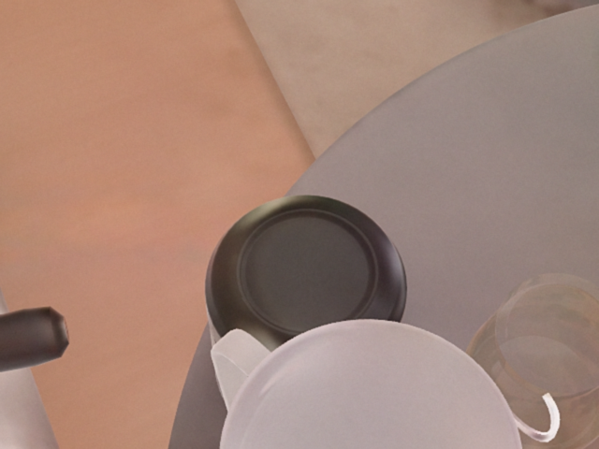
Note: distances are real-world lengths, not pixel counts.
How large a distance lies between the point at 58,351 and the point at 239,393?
10.7cm

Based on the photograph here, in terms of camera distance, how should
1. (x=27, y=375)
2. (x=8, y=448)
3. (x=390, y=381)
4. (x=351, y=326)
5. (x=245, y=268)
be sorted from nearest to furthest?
(x=351, y=326), (x=390, y=381), (x=245, y=268), (x=8, y=448), (x=27, y=375)

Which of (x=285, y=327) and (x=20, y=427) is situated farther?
(x=20, y=427)

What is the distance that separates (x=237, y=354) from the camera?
666 millimetres

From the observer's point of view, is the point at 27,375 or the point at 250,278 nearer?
the point at 250,278

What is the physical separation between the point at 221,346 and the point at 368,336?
2.74 inches

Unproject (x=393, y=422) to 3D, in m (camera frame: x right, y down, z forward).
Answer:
(0.049, 0.104, 0.749)

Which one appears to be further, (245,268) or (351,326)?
(245,268)

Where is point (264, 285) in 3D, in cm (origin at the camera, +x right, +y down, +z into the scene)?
(-1.8, 3.2, 75.0)

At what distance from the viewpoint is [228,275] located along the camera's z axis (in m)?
0.753

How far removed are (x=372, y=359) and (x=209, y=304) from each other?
111 millimetres

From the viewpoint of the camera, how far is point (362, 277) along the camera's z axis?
2.470 feet

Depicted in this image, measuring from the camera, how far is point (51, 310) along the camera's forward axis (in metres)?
0.698

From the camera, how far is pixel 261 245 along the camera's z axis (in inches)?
29.95

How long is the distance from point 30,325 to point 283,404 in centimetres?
12.9

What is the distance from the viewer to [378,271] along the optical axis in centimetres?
75.3

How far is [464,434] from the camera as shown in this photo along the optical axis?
70.2cm

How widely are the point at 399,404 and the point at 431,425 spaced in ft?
0.065

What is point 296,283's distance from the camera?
2.462 feet

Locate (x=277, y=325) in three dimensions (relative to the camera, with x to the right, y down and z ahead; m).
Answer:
(-0.011, 0.053, 0.739)

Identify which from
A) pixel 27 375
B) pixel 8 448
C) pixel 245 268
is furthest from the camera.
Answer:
pixel 27 375

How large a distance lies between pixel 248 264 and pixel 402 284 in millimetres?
83

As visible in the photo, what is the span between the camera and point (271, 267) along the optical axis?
0.755 m
